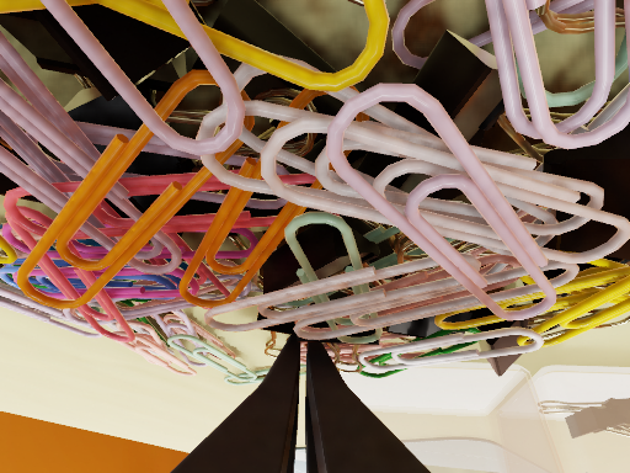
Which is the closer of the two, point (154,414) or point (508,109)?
point (508,109)

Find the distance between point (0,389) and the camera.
8.5 inches

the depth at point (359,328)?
2.8 inches

